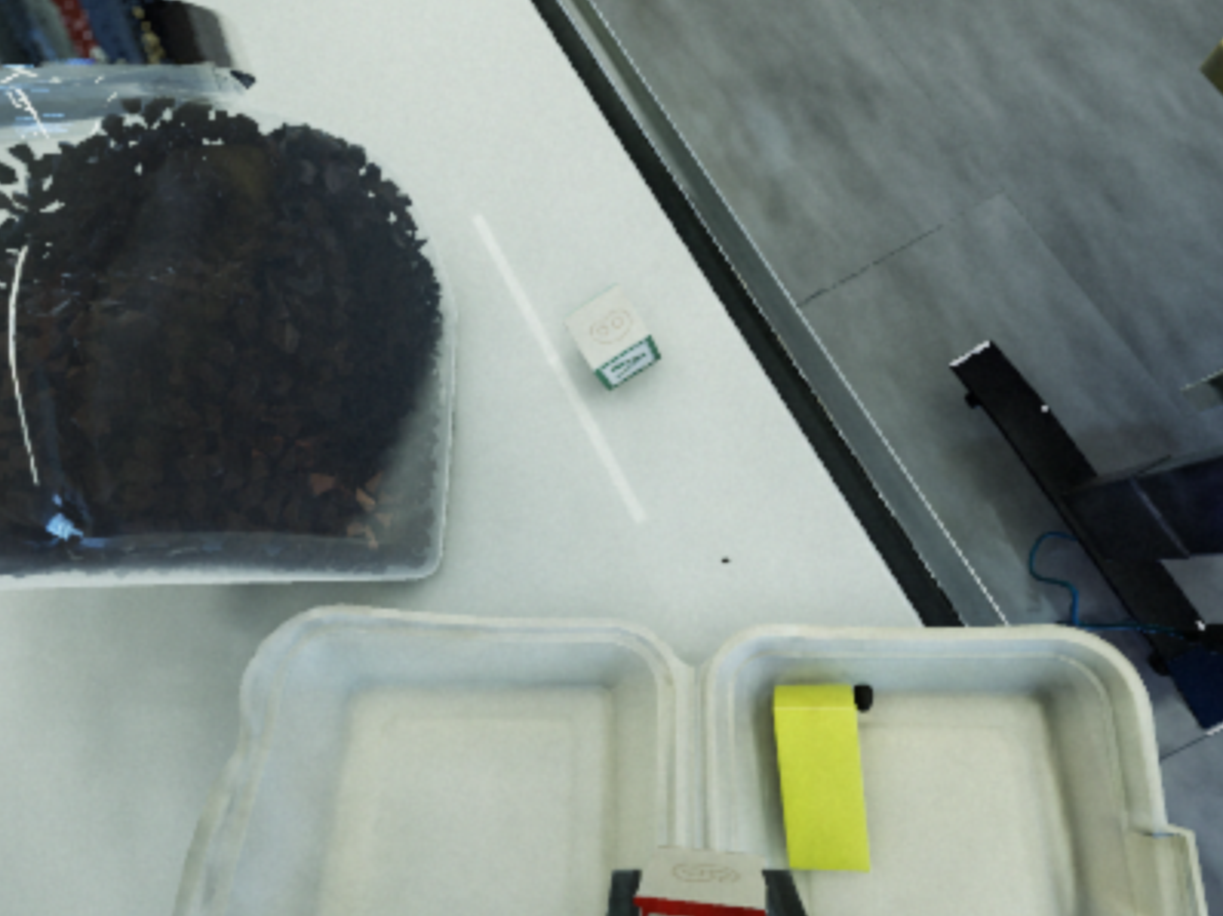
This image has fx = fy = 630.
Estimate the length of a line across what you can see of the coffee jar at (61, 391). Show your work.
Actual span: about 12.5 cm
Opposite edges: (61, 68), (61, 587)
Span in pixels = 587 - 68 = 519 px
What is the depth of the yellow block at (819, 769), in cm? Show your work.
Actual span: about 6.6 cm
Opposite edges: (812, 685), (829, 869)
Span in pixels = sqrt((829 - 812)^2 + (869 - 685)^2) = 185 px
Distance = focal length * actual span / span in pixels = 630 * 6.6 / 185 = 22.5 cm
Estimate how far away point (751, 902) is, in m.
0.136
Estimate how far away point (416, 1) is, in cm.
35.9
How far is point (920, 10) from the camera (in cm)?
123.8
